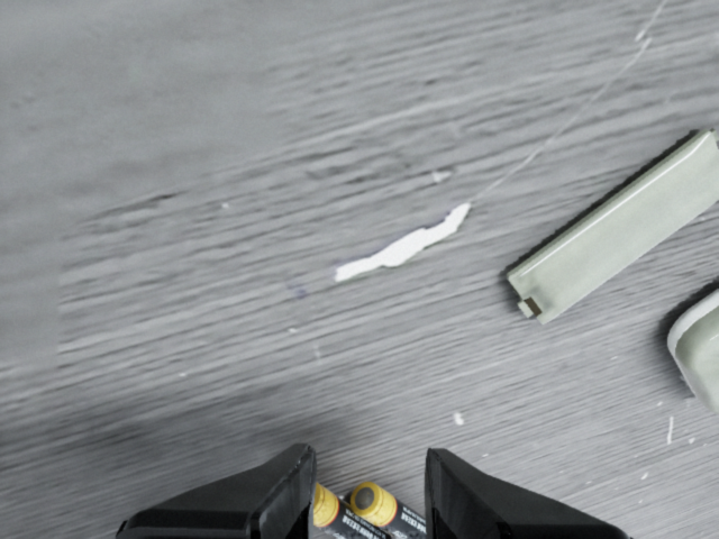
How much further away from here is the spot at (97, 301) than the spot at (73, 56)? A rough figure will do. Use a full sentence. Measured from the camera, the spot at (97, 301) sits behind the spot at (73, 56) by 3 cm.
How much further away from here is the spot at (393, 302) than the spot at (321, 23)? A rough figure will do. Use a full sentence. Measured from the camera, the spot at (393, 302) sits behind the spot at (321, 23) by 5 cm.
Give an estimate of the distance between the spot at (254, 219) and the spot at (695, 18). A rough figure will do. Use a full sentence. A straight line from the spot at (254, 219) to the spot at (695, 18) would be 10 cm long.
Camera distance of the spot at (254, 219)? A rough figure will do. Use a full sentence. Measured from the camera, the spot at (254, 219) is 17 cm away.
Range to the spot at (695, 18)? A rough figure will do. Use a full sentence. The range from the camera to the spot at (695, 18) is 17 cm.
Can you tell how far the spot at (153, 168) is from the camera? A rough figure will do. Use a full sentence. The estimated depth of the spot at (153, 168) from the camera is 15 cm.
